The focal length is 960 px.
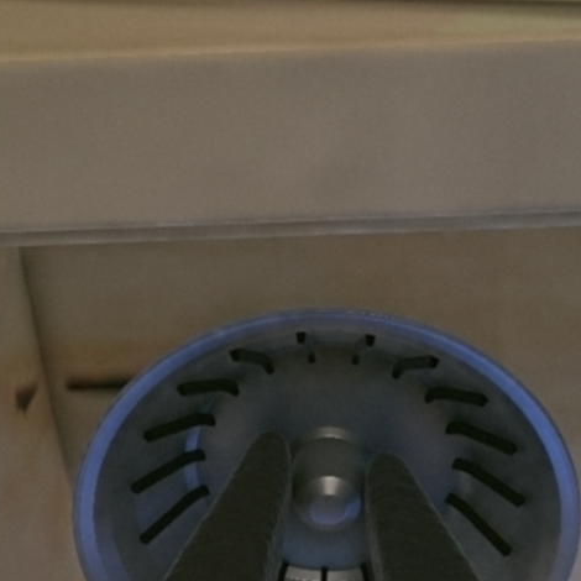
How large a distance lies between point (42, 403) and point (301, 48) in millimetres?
164

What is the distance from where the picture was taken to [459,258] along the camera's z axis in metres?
0.222

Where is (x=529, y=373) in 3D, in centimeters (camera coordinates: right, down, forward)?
(6.0, 2.1, 23.4)

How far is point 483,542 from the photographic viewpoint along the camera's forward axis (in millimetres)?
161

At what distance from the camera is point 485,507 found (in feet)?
0.529

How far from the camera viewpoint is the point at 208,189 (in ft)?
0.325

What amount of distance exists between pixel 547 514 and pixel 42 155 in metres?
0.094

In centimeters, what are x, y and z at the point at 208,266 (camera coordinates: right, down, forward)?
(-1.9, -0.5, 22.6)

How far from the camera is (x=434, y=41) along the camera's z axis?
9.3cm

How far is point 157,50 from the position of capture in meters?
0.094

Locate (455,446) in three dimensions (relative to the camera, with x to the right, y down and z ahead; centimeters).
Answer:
(2.9, 2.7, 16.3)

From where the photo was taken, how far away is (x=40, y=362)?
236 mm

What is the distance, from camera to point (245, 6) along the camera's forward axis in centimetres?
11.8

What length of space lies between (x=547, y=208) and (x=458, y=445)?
74 mm

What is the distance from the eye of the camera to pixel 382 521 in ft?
0.460
